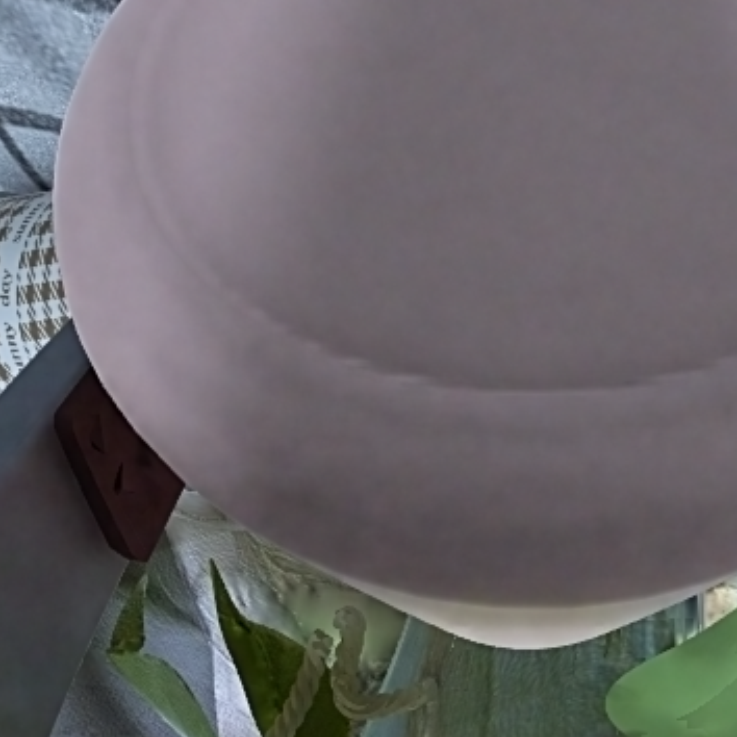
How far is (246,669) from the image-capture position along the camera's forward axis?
0.345 metres

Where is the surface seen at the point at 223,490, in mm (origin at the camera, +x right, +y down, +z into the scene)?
(-6, 5, 28)

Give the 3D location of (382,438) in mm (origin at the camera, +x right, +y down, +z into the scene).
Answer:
(0, 3, 25)

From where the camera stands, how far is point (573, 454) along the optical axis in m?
0.023

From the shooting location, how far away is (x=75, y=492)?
0.169ft

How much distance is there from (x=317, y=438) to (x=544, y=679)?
208 millimetres

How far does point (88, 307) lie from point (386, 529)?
0.018 m

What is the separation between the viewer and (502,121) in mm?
31

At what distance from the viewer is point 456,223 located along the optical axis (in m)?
0.029

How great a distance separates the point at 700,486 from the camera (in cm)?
2.2

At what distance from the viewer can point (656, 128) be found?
1.13 inches

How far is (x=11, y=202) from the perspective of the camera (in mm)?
161

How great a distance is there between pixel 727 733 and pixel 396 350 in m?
0.190

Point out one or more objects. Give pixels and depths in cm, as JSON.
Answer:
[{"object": "pink cup", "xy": [525, 213], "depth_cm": 2.8}]
